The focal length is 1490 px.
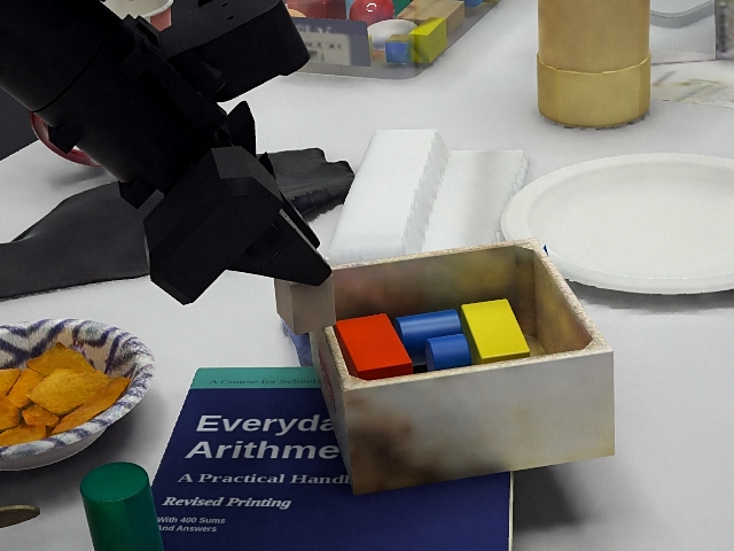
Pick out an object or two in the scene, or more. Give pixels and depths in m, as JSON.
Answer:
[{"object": "green cylinder block", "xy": [124, 513], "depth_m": 0.650}]

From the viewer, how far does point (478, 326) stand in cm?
80.7

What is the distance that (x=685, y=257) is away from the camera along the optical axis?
101.2cm

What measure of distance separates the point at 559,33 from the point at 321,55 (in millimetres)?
255

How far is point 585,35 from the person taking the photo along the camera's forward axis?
118.8 cm

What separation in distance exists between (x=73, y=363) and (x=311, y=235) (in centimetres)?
24.1

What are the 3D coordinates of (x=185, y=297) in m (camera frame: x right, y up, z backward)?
(-0.076, -0.009, -0.622)

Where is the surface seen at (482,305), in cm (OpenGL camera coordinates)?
(6.4, -1.7, -82.8)

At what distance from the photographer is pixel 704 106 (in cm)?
125.1

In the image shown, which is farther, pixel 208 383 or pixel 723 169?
pixel 723 169

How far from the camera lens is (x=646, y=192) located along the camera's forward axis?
110.8cm

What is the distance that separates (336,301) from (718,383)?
233 millimetres

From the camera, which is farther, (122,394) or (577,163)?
(577,163)

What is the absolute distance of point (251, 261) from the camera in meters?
0.690

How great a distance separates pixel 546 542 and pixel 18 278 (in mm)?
457

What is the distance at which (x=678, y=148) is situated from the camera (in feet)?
3.863

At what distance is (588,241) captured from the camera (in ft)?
3.425

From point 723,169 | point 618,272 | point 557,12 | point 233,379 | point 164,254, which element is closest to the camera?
point 164,254
